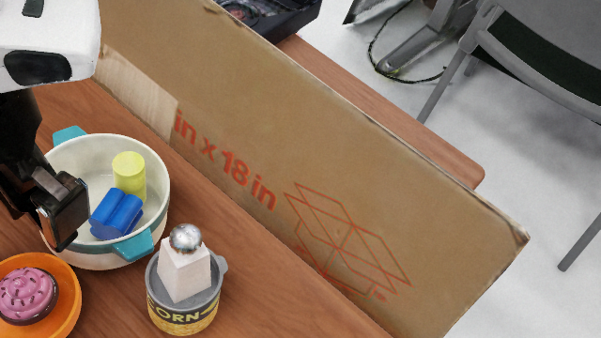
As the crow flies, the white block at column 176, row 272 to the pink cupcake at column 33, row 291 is 12.2cm.
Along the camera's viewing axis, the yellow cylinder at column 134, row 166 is 57.1cm out.
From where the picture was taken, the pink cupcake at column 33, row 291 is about 48.9cm away.
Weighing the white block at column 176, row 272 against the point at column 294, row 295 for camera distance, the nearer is the white block at column 176, row 272.
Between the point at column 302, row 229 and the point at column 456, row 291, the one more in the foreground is the point at column 456, row 291.
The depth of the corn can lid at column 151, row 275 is 51.9cm.
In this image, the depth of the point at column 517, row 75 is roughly 127.6cm.
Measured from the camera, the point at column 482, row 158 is 179.3cm away.
